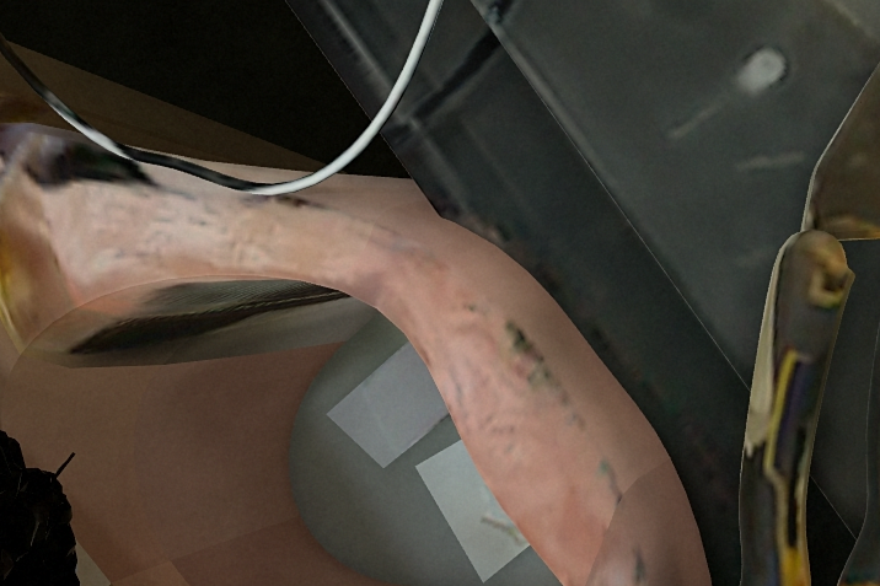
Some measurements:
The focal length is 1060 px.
Find the left/right offset of point (299, 543) relative to the tips of the gripper. Use meters.
=> 0.120 m to the left
gripper pushed 0.3 m where it points... still short of point (299, 543)?
=> Yes
